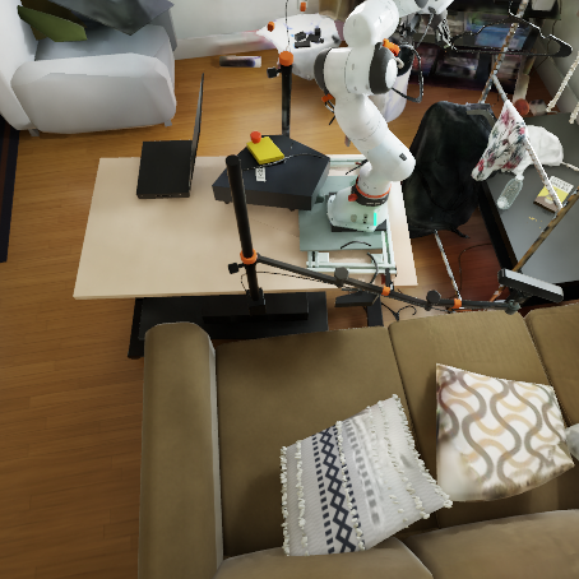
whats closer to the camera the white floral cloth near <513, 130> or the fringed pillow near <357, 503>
the fringed pillow

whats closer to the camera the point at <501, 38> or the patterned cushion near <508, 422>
the patterned cushion near <508, 422>

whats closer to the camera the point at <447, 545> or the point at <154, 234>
the point at <447, 545>

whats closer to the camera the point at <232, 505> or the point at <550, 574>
the point at <550, 574>

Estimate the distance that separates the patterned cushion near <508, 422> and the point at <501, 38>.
2.34 meters

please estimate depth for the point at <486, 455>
1.58 meters

